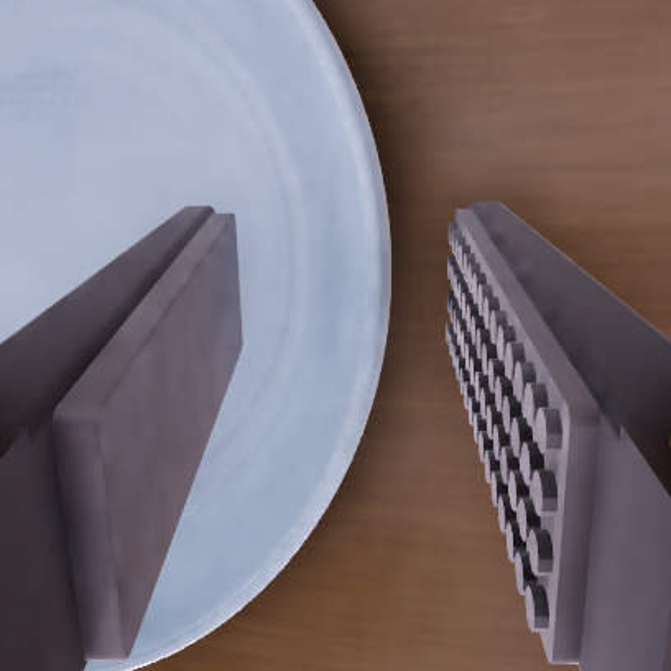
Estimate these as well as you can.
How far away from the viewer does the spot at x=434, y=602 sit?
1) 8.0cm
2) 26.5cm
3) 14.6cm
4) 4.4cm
3
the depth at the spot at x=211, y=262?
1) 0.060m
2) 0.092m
2
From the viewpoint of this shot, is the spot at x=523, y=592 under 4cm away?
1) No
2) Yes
1
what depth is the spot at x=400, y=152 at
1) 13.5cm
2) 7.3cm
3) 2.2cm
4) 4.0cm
1
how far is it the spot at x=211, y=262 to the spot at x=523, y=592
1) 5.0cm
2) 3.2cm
1
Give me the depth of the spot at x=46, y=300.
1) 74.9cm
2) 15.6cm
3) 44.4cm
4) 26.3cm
2
